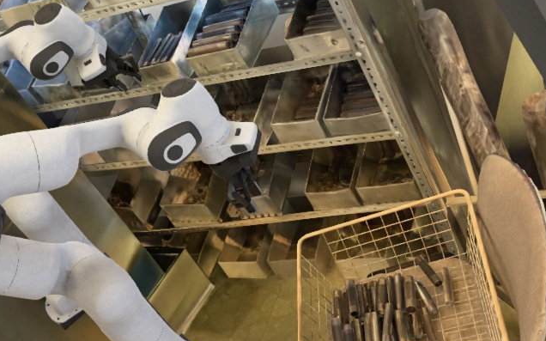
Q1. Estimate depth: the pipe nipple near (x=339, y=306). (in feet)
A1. Maybe 6 ft.

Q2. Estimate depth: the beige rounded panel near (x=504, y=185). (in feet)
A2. Maybe 5 ft.

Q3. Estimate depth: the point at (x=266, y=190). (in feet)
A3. Maybe 9 ft.

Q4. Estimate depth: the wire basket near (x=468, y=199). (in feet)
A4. Maybe 6 ft.

